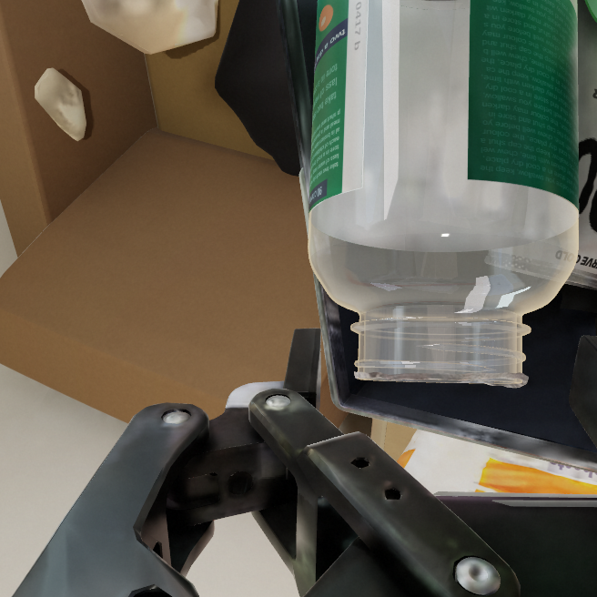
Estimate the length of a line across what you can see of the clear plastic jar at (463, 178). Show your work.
Real span ~ 7.4 cm
Endpoints: (310, 178), (578, 178)
Span in the image = 578 - 310 = 268 px
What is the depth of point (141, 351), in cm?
85.9
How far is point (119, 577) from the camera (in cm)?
8.0
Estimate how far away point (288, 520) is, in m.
0.125
